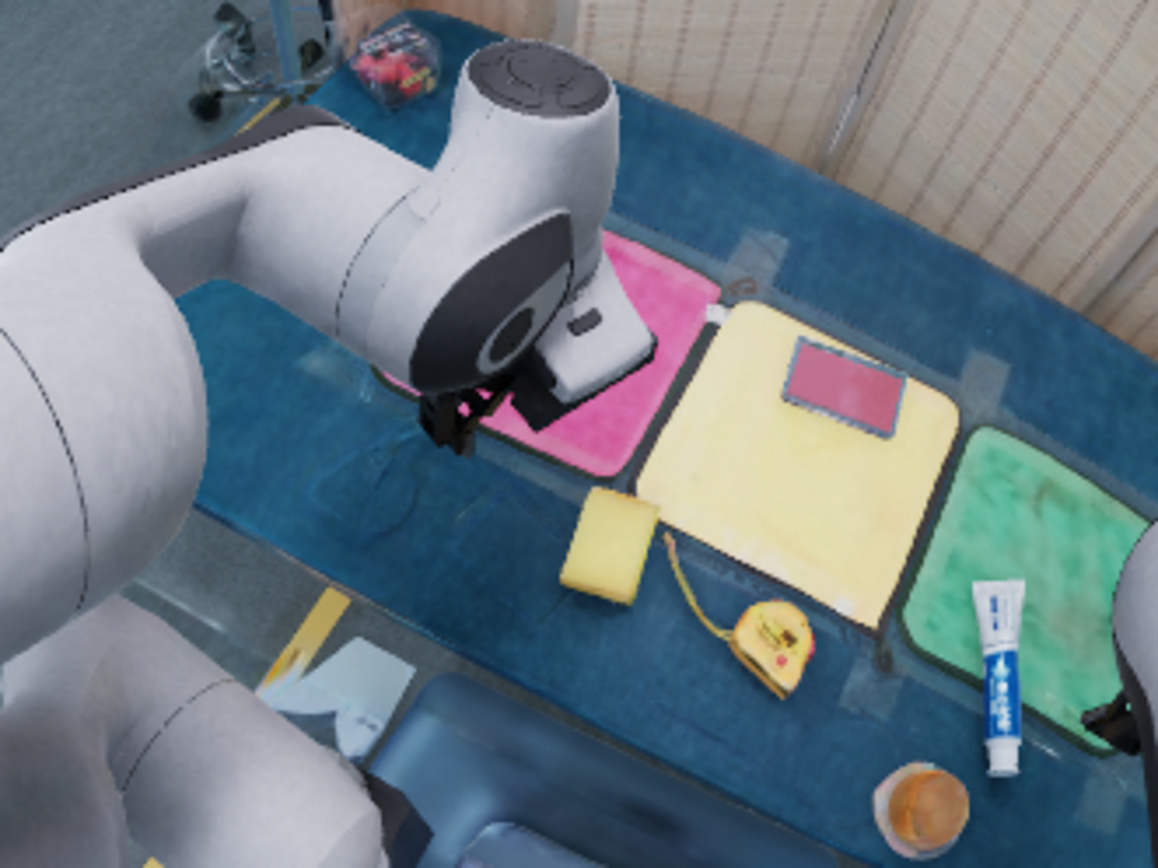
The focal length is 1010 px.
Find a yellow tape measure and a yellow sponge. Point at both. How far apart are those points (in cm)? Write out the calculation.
Yellow tape measure: at (767, 645), depth ≈ 91.6 cm
Yellow sponge: at (617, 519), depth ≈ 93.4 cm
Offset across the image ≈ 17.9 cm
Depth offset = 93.4 - 91.6 = 1.8 cm
Straight-line distance = sqrt(offset across the image^2 + depth offset^2) = sqrt(17.9^2 + 1.8^2) = 18.0 cm
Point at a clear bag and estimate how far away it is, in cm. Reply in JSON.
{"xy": [386, 36], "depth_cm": 106.9}
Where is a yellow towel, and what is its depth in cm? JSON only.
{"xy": [879, 519], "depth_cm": 99.8}
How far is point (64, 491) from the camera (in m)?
0.24
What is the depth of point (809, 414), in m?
1.03
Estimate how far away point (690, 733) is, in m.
0.91
